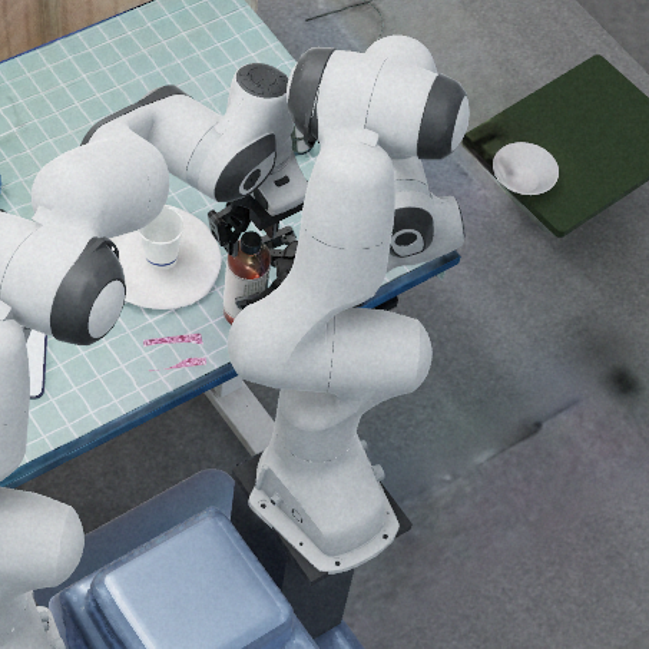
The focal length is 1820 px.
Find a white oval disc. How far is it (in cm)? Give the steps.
Pixel: (535, 165)
Edges: (493, 168), (558, 168)
Apparent span = 558 - 493 = 65 px
Actual span ~ 13.2 cm
Depth = focal length * actual span / apparent span = 1820 * 13.2 / 65 = 369.6 cm
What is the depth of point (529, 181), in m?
3.634
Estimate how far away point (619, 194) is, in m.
3.646
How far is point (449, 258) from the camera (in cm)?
282.6
